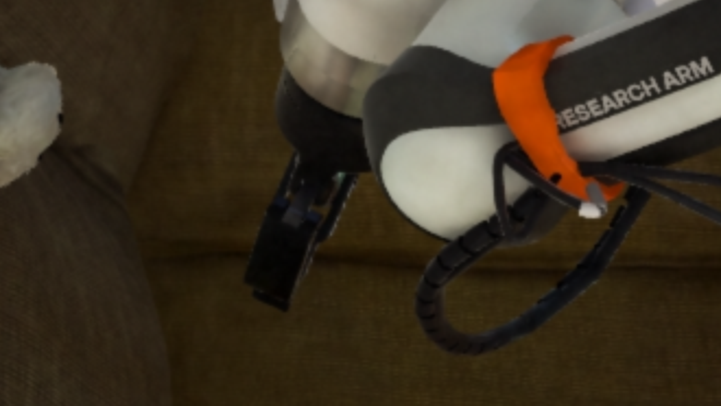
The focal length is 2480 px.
Depth reading at pixel (x=516, y=81)? (Unit: centimetres) Roughly is fine. 101 cm.
Depth reading at pixel (x=182, y=219)? (Unit: centimetres) Roughly is fine. 178 cm.
Depth reading at pixel (x=160, y=241)? (Unit: centimetres) Roughly is fine. 178 cm.
Depth reading at pixel (x=12, y=134)? (Unit: centimetres) Roughly is fine. 135 cm.
Depth reading at pixel (x=127, y=201)? (Unit: centimetres) Roughly is fine. 178 cm.
Depth reading at pixel (x=398, y=289)? (Unit: centimetres) Roughly is fine. 177 cm.
please estimate depth for pixel (x=12, y=38)
(Unit: centimetres) Roughly is fine. 157 cm.
